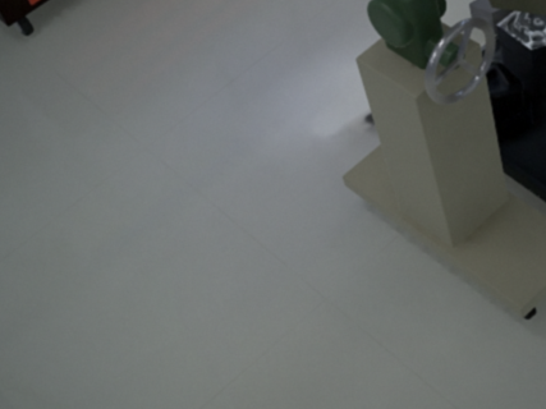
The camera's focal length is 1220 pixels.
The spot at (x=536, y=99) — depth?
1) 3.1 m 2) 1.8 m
1
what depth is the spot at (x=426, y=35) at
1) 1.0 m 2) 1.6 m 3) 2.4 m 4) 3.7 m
3
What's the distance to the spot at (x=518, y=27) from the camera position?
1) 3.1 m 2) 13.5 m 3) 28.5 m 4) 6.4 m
1
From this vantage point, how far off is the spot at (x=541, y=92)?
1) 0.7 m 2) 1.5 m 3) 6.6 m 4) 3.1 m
4
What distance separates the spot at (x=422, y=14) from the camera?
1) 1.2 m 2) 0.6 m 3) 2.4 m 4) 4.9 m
3
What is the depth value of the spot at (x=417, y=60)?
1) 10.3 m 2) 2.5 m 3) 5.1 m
2
